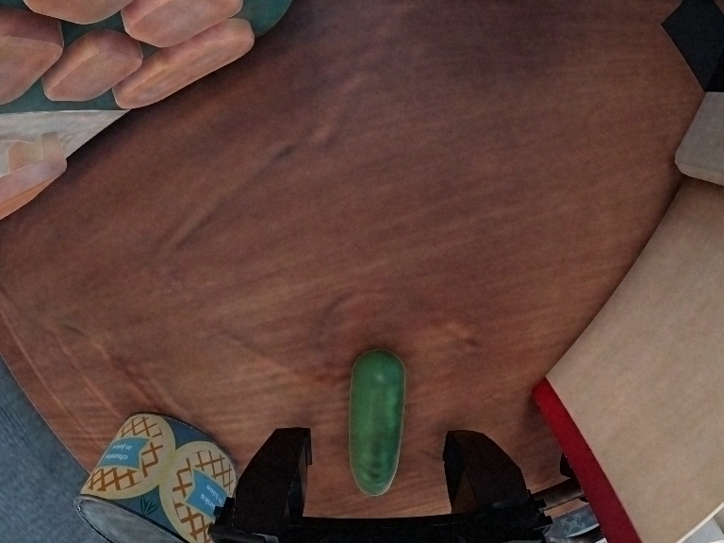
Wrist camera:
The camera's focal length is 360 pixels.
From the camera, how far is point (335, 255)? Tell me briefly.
Roughly 10.9 cm.
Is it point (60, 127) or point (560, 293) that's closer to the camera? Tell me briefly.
Point (60, 127).
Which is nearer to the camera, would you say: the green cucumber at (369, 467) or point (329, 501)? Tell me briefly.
Should be the green cucumber at (369, 467).
